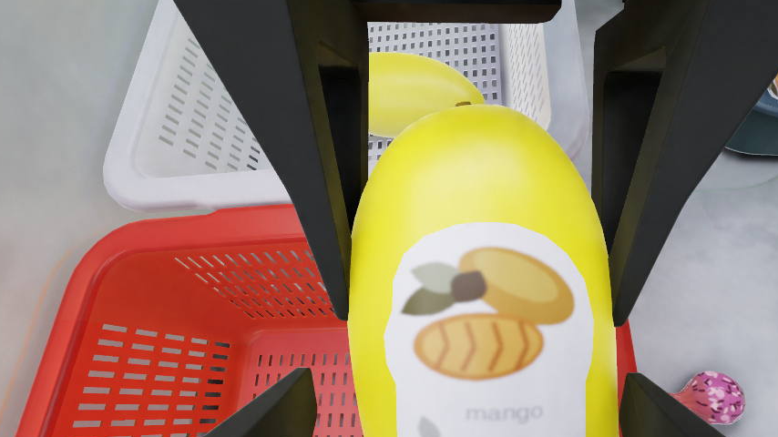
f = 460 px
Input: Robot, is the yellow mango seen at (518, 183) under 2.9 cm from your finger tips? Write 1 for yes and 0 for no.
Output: 0
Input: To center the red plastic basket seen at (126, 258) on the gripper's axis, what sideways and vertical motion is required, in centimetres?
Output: It's 17.4 cm left and 3.9 cm down.
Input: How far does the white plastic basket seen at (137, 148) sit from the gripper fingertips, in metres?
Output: About 0.253 m.
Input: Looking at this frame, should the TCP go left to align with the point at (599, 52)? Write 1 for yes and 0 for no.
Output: 0
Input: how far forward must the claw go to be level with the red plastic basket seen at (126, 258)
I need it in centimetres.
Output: 12.1 cm more.
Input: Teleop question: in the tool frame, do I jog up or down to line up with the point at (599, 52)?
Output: The gripper should go up.
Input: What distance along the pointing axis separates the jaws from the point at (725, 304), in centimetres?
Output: Approximately 15.5 cm.
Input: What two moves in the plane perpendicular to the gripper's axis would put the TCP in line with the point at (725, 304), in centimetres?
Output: You'd move 15.6 cm right and 8.5 cm down.
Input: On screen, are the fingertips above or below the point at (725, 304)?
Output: In the image, the fingertips are below the point at (725, 304).
